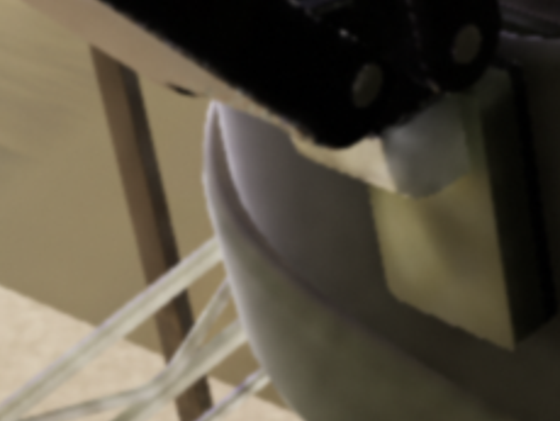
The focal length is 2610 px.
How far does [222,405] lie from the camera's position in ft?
1.42

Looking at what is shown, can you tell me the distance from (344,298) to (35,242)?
1187 mm

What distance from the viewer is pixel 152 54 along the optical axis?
254 millimetres

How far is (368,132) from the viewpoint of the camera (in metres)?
0.26

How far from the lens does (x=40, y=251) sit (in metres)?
1.51

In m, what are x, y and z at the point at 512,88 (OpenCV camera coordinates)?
(0.025, -0.013, 0.284)

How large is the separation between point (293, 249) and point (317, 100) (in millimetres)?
98

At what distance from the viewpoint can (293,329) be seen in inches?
14.13

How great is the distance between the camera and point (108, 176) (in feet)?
5.13

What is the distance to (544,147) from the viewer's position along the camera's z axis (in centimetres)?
29.0

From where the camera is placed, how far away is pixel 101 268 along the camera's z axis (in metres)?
1.49

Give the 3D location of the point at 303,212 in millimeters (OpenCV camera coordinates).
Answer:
(3, 0, 344)

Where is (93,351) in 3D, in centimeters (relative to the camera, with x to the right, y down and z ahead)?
(-3.2, 2.5, 45.4)

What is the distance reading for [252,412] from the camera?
1346 millimetres
